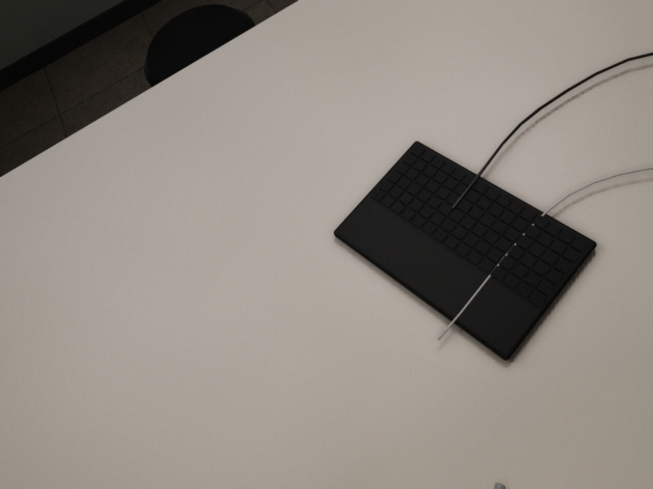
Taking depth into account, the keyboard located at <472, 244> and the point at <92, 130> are 74.6 centimeters apart.
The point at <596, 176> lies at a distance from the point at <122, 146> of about 80.0 centimeters.
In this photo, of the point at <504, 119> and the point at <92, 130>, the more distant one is the point at <92, 130>.
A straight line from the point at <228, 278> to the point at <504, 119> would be 49.2 centimeters long.
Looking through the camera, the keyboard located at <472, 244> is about 71.2 centimeters away.
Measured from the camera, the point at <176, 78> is 101.2 centimeters away.
